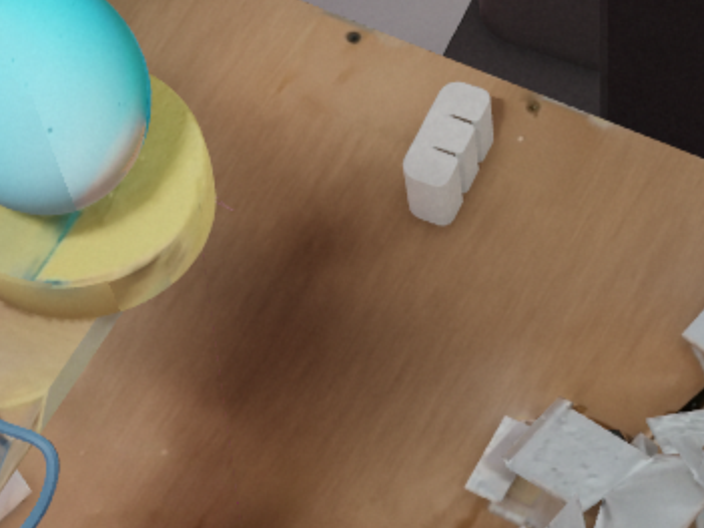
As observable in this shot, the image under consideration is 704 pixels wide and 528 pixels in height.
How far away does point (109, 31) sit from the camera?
29.85 inches

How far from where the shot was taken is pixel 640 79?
1.538 meters

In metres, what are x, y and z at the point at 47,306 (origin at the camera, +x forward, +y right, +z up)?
(0.826, -0.115, -0.016)

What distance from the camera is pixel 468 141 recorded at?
4.046 feet

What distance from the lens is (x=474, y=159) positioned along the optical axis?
1257mm

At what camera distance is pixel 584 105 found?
181.9cm

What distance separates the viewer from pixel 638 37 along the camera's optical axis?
1.496m

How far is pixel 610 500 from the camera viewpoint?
1.108m

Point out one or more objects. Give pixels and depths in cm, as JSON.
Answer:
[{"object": "light blue egg", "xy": [45, 63], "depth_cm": 73.6}]

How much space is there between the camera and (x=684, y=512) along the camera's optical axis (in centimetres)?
110.1
